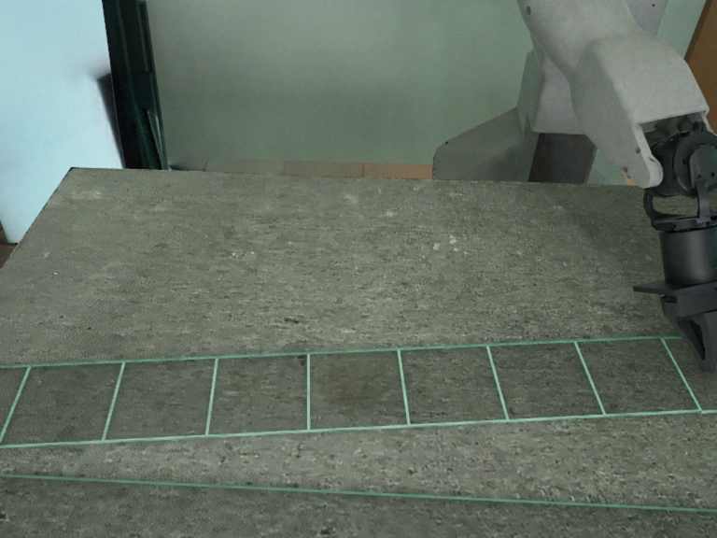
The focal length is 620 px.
[INFO] the point at <695, 277> camera distance (centimetres): 62.4
[INFO] estimated depth of the point at <633, 65> (centimetres): 64.9
[INFO] camera-to-point at <621, 76> distance (centimetres): 64.1
[INFO] the point at <554, 87> camera range (centimetres): 113.2
[INFO] the point at <611, 29> distance to camera (centimetres): 68.2
[INFO] camera distance the point at <559, 90> minus the point at <647, 130> (centimetres): 45.2
[INFO] the point at <554, 87> to the point at <559, 90> dist (centimetres): 1.2
[INFO] the point at <633, 65>–the point at <621, 76> distance (centimetres): 2.2
